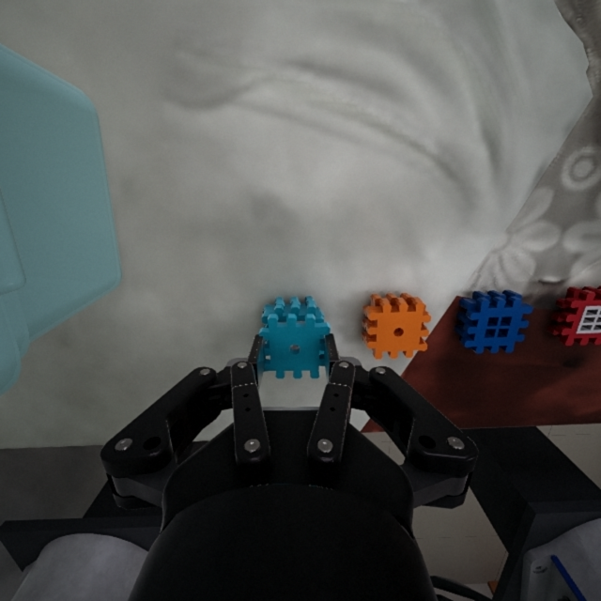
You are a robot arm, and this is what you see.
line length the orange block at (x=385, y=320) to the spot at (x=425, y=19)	19.3 centimetres
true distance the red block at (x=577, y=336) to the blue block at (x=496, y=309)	8.6 centimetres
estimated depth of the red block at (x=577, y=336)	23.3 centimetres
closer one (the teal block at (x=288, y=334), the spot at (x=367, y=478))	the spot at (x=367, y=478)
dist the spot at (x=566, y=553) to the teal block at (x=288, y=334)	42.3 centimetres
